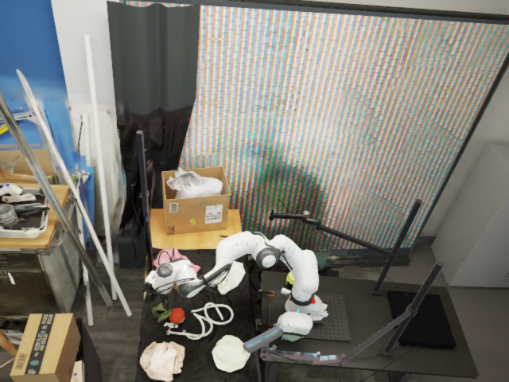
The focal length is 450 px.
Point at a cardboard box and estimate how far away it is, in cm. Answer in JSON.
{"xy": [46, 355], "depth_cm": 224.1}
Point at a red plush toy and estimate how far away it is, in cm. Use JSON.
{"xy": [179, 313], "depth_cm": 234.0}
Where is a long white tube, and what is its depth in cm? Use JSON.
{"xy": [108, 233], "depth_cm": 308.6}
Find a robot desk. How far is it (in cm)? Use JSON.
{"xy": [355, 310], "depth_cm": 266.1}
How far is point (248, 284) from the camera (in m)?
2.60
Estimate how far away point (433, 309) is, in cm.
267.5
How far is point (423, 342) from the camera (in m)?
2.50
